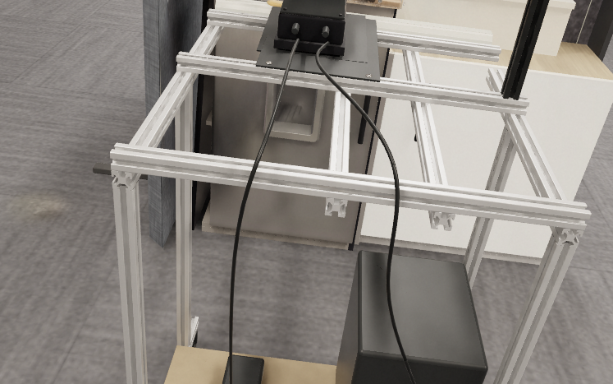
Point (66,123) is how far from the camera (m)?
1.87 m
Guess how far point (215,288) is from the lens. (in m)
1.34 m
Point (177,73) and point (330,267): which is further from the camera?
Point (330,267)
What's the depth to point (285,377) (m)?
1.05 m
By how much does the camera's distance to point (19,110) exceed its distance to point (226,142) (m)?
0.55 m
